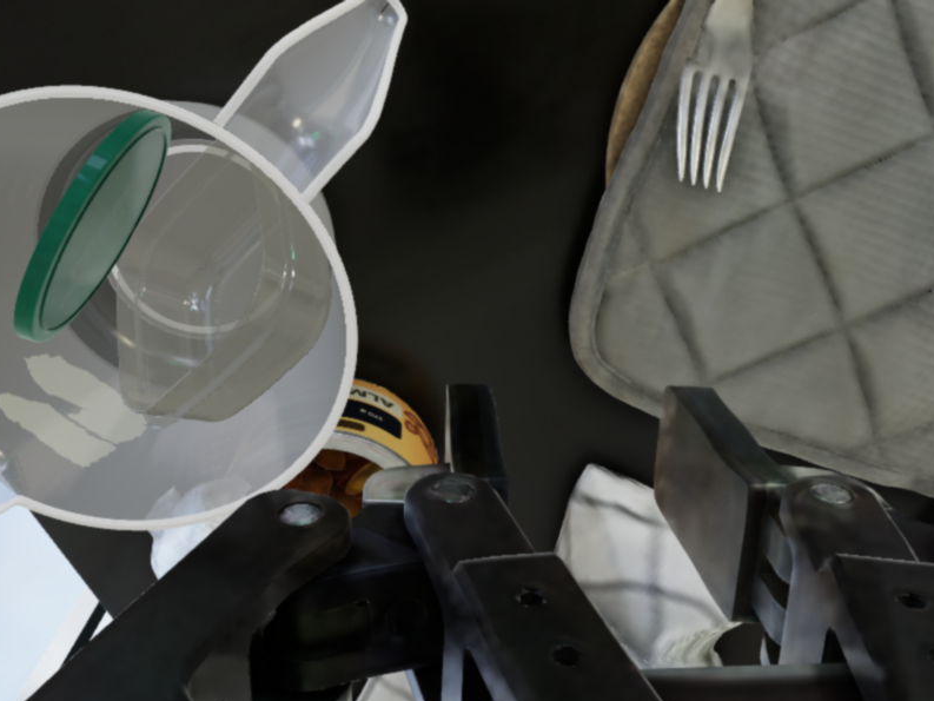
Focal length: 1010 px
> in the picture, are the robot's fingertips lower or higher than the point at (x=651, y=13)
Lower.
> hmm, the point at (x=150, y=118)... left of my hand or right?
left
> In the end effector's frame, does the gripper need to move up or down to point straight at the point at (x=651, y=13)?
up
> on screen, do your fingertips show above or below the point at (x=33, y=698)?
Above.
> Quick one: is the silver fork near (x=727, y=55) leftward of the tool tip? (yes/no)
No.
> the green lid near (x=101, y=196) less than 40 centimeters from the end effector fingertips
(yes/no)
Yes.
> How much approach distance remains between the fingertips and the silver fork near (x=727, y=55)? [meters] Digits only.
0.208
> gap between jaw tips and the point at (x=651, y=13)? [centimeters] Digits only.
24.5
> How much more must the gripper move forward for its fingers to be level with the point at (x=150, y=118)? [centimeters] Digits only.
17.9
